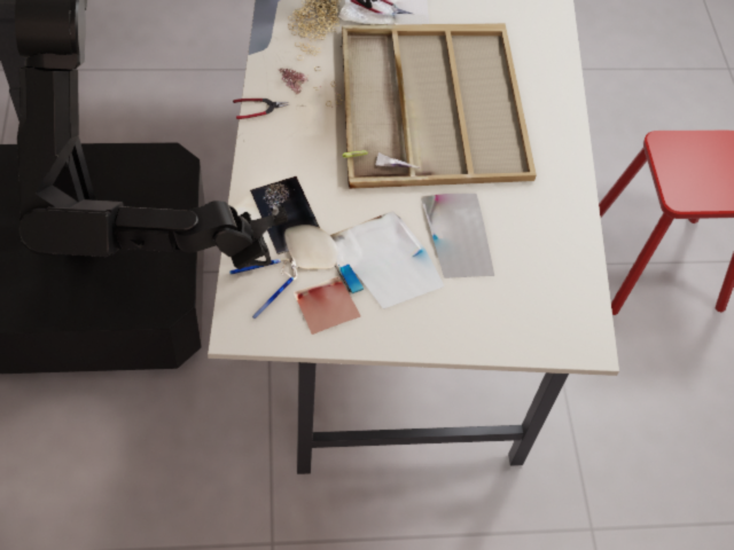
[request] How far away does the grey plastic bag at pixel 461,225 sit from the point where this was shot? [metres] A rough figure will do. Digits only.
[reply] 2.1
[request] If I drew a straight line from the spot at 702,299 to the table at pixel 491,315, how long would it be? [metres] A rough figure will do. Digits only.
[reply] 1.2
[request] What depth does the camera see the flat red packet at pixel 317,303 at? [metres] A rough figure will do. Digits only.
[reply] 2.0
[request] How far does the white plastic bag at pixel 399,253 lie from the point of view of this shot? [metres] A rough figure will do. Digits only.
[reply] 2.1
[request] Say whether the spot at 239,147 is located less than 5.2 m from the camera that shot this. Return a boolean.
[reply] True
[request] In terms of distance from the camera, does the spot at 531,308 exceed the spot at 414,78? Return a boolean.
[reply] False
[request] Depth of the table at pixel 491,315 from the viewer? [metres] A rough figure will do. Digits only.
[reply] 2.0
